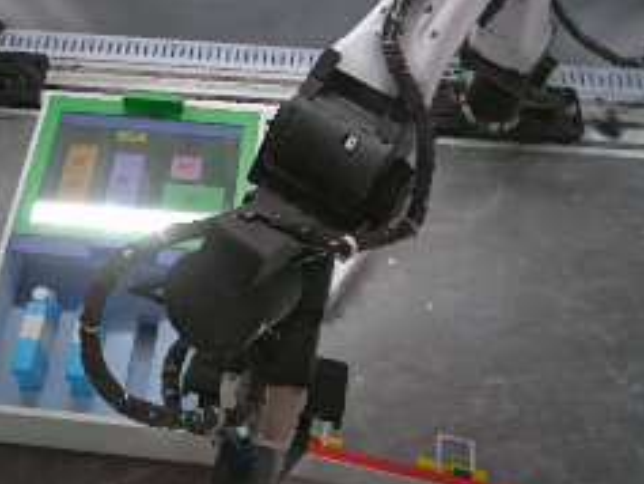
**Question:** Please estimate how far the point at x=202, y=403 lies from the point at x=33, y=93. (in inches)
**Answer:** approx. 20.8 in

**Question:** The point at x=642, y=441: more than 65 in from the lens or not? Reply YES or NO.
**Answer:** NO

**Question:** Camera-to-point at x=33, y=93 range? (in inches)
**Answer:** approx. 35.6 in

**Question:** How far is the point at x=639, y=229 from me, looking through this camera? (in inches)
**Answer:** approx. 35.6 in

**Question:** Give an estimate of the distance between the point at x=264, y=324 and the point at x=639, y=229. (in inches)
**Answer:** approx. 23.2 in

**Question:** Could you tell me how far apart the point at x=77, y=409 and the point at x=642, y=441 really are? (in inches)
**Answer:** approx. 19.8 in

